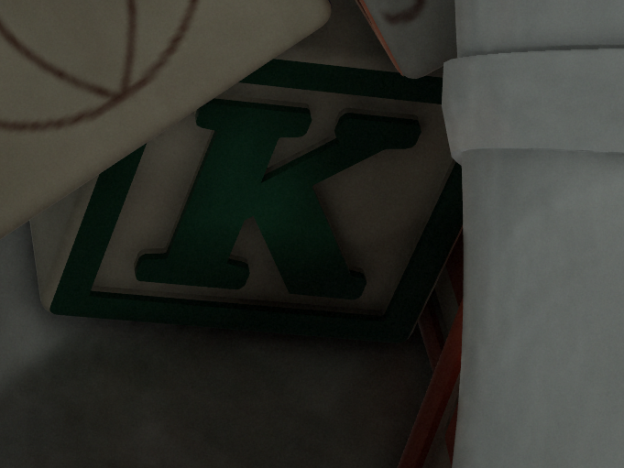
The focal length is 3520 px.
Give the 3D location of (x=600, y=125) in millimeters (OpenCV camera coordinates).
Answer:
(13, -5, 159)

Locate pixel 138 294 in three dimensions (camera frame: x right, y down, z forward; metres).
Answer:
(-0.013, 0.005, 0.268)

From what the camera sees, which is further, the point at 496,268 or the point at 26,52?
the point at 26,52

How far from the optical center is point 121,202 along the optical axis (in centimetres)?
25.9

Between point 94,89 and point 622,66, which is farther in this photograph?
point 94,89

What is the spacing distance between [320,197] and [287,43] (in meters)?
0.038

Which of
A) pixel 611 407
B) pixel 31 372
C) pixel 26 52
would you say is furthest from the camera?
pixel 31 372

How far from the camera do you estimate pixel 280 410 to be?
10.59 inches

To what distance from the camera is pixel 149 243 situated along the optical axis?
26.4 centimetres

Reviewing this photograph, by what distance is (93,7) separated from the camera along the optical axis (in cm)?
22.1

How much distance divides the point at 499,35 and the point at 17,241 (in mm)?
111

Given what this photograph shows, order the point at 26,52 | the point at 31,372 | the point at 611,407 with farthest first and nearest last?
the point at 31,372
the point at 26,52
the point at 611,407

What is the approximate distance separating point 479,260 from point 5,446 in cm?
9.5

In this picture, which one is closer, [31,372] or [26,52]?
[26,52]

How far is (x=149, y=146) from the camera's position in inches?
10.10

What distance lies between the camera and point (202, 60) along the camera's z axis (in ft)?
0.737

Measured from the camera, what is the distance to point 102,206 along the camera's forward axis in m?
0.259

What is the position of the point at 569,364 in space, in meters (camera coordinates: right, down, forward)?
(0.012, 0.006, 0.158)

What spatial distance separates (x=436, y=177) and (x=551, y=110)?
0.102 meters

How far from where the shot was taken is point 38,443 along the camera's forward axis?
0.851ft

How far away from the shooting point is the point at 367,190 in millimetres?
264
